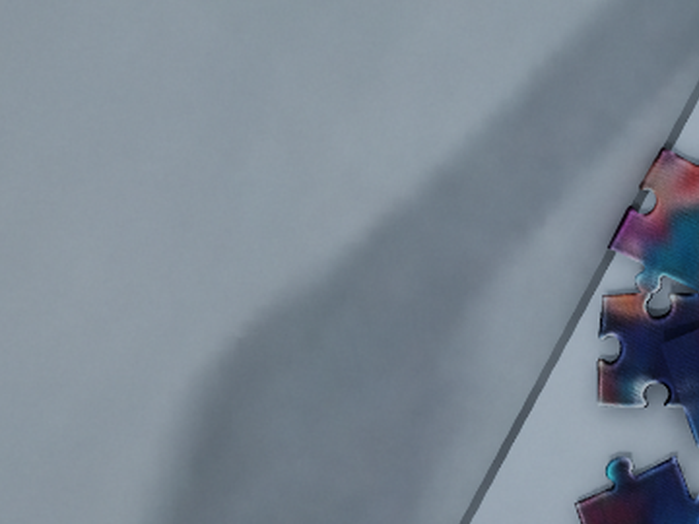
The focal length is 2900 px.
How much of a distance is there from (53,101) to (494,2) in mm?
232

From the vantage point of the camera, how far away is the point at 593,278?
1.168m

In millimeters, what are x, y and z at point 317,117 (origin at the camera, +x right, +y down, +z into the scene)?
(-10, -47, 944)

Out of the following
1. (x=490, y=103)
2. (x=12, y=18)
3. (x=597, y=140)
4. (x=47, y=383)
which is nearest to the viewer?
(x=12, y=18)

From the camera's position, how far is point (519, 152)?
1070mm

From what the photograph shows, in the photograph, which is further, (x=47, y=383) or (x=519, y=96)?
(x=519, y=96)

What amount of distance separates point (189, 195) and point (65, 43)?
98mm

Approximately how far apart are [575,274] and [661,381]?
2.18 inches

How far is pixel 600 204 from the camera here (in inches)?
45.13

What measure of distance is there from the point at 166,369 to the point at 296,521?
13.5cm

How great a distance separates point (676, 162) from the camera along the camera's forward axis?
45.82 inches

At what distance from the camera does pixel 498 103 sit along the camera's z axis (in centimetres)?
104.1

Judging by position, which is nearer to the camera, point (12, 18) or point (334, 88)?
point (12, 18)

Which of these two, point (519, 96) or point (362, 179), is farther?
point (519, 96)

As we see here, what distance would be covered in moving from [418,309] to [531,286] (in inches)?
3.26

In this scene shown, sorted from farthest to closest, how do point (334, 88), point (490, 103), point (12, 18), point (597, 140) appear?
point (597, 140) > point (490, 103) > point (334, 88) > point (12, 18)

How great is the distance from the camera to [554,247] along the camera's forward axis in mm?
1128

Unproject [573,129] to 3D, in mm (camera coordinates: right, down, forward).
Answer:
(85, -51, 1099)

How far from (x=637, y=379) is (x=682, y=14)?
0.145 metres

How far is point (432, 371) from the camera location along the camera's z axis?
1.086 meters

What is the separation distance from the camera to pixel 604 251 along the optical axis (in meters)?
1.168

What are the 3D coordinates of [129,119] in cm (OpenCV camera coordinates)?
(-6.5, -4.2, 85.7)

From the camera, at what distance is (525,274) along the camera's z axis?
111.7cm
